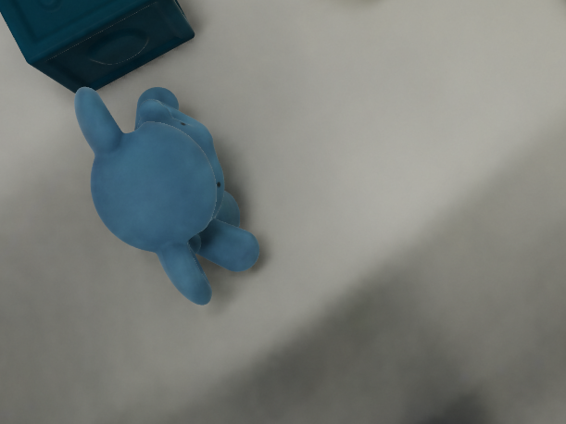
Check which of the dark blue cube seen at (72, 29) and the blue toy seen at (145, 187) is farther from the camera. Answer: The dark blue cube, it's more distant.
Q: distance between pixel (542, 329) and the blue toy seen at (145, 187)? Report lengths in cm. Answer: It comes to 17.1 cm.
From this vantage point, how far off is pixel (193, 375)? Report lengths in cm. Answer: Close to 29.9 cm.
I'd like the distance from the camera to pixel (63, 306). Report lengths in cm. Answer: About 30.5 cm from the camera.
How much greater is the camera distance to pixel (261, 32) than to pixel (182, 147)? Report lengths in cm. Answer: About 8.2 cm.
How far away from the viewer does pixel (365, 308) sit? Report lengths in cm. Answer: 29.5 cm or so.
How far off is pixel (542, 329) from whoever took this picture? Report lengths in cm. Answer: Somewhere near 28.9 cm.
